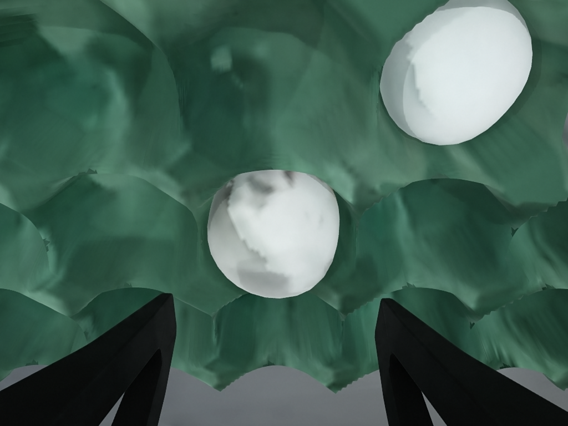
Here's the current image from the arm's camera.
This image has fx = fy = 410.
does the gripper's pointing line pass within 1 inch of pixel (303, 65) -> No
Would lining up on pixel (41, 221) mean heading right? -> No
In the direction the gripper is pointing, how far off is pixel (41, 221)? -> That'd be 1.2 inches.
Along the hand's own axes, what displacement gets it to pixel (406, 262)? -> Move the gripper 1.9 inches to the right, 0.5 inches down and 1.7 inches forward.
